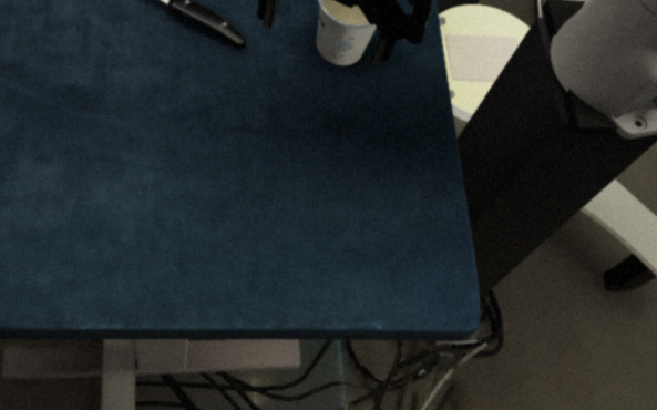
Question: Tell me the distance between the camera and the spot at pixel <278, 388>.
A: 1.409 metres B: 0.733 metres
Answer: A: 1.409 metres

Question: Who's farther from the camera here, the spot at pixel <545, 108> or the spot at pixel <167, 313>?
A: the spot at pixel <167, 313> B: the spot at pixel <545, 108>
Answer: B: the spot at pixel <545, 108>

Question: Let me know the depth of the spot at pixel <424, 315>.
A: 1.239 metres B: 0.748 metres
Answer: B: 0.748 metres

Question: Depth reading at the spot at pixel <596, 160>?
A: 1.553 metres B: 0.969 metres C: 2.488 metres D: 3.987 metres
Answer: B: 0.969 metres

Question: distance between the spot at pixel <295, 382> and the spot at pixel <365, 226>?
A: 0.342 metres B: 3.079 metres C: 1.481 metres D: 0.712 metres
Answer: D: 0.712 metres

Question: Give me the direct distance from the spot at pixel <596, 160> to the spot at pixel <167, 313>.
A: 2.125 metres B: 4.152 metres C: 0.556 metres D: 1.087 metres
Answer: C: 0.556 metres

